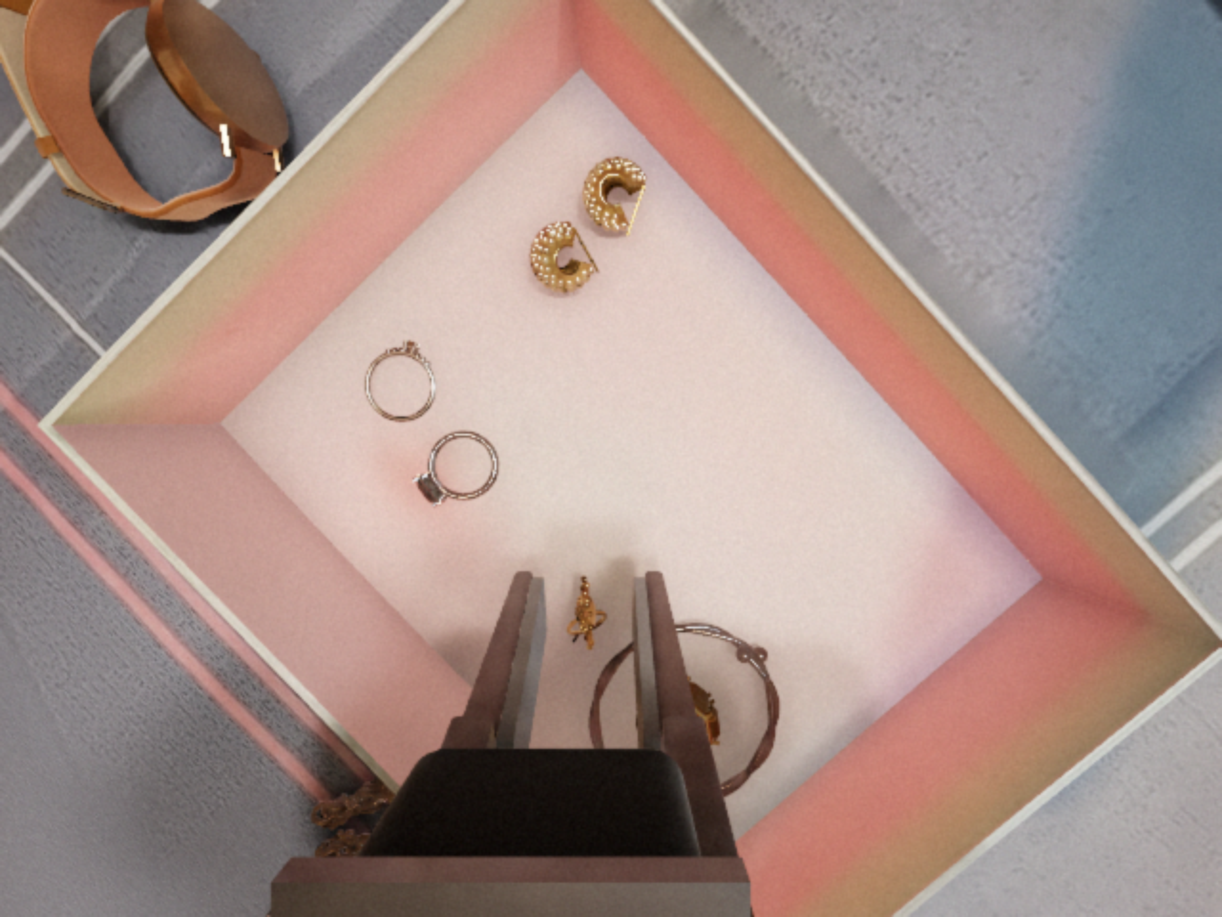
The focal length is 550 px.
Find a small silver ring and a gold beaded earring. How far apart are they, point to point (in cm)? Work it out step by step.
Small silver ring: at (407, 344), depth: about 15.5 cm
Gold beaded earring: at (543, 260), depth: about 14.2 cm
Gap in the image plane: about 4.4 cm
Depth gap = 15.5 - 14.2 = 1.3 cm
Total distance = sqrt(gap in the image plane^2 + depth gap^2) = sqrt(4.4^2 + 1.3^2) = 4.6 cm
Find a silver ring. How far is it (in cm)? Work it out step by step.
Pixel: (430, 484)
Edges: (427, 501), (488, 440)
Size in the image = sqrt((488 - 427)^2 + (501 - 440)^2) = 86 px
True size: about 2.4 cm
Distance from the camera = focal length * true size / size in the image = 550 * 2.4 / 86 = 15.3 cm
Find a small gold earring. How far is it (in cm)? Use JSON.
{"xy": [594, 180], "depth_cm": 14.2}
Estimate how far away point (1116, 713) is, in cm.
11.5
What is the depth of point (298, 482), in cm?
16.2
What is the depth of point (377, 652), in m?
0.142
